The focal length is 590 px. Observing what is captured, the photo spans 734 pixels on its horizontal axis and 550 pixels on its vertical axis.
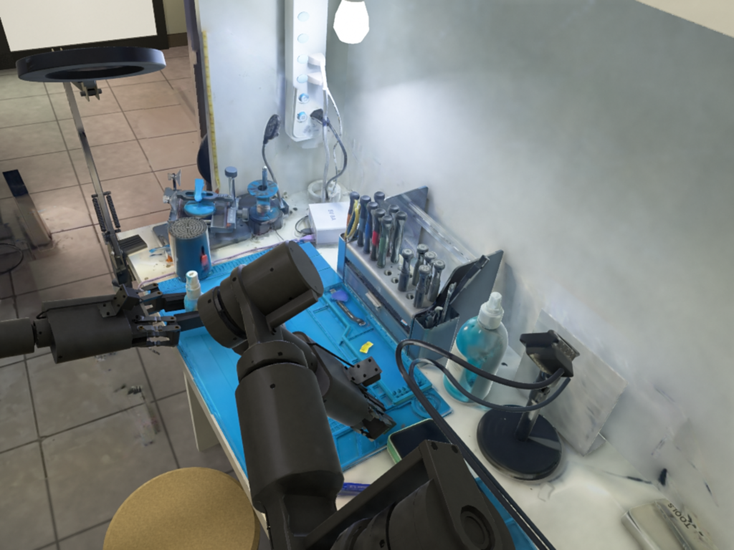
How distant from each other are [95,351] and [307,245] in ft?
1.46

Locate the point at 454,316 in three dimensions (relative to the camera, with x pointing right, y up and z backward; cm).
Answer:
(13.5, -6.5, -91.5)

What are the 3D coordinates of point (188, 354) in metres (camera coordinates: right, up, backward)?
(-0.274, -0.121, -0.905)

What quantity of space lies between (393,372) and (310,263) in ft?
1.34

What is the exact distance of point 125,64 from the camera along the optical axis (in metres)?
0.67

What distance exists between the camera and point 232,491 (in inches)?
41.68

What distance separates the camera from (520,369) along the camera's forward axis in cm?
88.9

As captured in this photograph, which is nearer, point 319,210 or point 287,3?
point 287,3

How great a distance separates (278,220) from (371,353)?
1.168ft

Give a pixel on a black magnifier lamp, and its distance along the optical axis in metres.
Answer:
[69,62], 0.627 metres

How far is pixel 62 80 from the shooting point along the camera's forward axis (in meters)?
0.74

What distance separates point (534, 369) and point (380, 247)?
0.977 ft

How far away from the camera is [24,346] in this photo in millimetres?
742

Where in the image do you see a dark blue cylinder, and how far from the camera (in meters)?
(196,253), 0.987 meters

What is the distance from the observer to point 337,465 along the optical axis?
41.5 cm

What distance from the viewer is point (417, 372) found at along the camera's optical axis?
90.5 cm

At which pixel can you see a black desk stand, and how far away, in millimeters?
[510, 453], 804 millimeters

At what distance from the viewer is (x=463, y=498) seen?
12.31 inches

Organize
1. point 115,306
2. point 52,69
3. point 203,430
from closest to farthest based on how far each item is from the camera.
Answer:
1. point 52,69
2. point 115,306
3. point 203,430

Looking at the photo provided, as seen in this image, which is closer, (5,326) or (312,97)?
(5,326)
